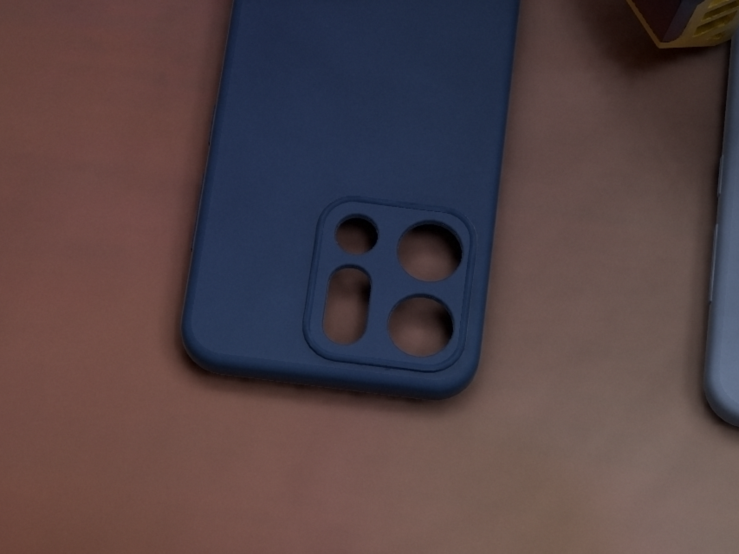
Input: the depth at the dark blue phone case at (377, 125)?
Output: 58.7cm
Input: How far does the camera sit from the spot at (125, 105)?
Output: 60.0cm
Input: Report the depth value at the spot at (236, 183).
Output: 58.1cm
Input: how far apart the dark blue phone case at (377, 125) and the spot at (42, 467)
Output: 11.9cm
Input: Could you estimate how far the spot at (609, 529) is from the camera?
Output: 56.2cm
